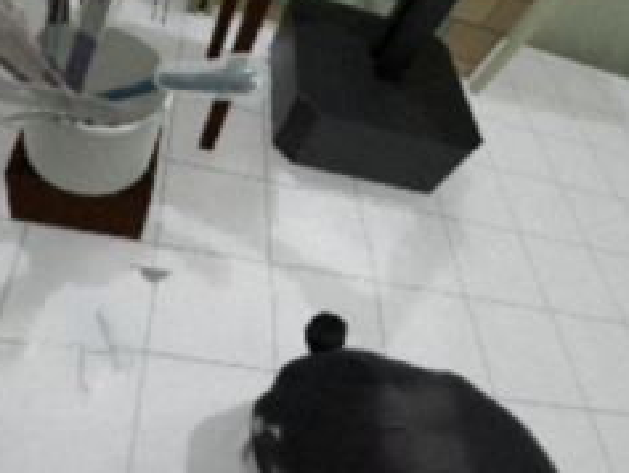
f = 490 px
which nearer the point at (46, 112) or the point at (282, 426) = point at (46, 112)
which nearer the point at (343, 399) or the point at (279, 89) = point at (343, 399)
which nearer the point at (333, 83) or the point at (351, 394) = point at (351, 394)
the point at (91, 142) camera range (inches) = 33
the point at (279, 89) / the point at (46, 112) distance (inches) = 35
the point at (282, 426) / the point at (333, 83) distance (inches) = 38
